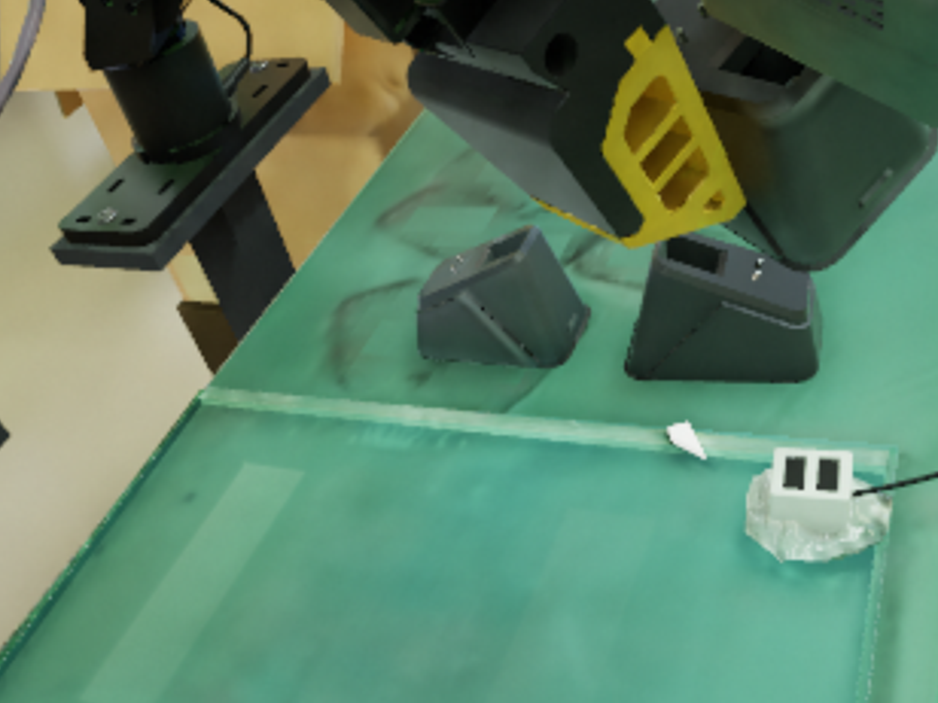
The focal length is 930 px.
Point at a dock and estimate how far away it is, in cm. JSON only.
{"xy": [765, 333], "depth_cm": 31.6}
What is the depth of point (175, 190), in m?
0.533
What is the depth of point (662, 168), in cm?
16.8
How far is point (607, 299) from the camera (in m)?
0.383
